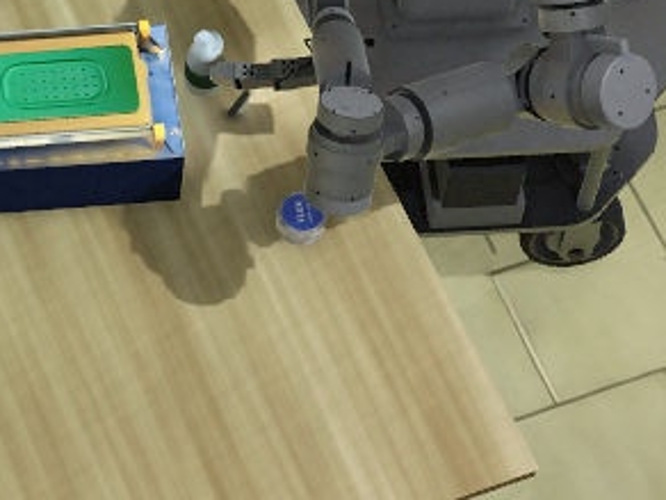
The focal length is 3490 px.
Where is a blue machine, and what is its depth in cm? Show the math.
Pixel: (51, 176)
Edges: (40, 29), (53, 209)
Span in pixels = sqrt((53 - 40)**2 + (209 - 29)**2) = 180 px
Real span ~ 18.2 cm
Distance from the camera = focal length * real span / span in pixels = 3490 * 18.2 / 180 = 352.9 cm
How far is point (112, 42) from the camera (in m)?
3.536
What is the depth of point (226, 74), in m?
3.473
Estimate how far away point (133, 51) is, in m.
3.532
